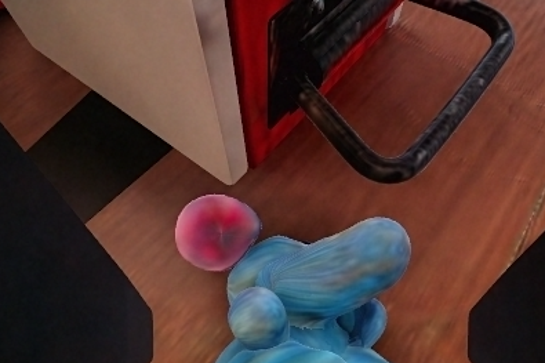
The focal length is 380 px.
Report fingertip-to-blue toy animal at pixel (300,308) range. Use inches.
0.4 inches

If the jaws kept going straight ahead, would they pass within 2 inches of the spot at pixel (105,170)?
No

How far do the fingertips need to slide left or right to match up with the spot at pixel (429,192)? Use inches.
2.1 inches right

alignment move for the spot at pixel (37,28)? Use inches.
4.5 inches left, 4.0 inches up

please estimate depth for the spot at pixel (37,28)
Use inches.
6.5 inches

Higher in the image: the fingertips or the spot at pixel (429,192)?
The spot at pixel (429,192)

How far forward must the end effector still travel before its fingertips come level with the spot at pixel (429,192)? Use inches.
2.8 inches

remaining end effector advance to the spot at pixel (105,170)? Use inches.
2.8 inches

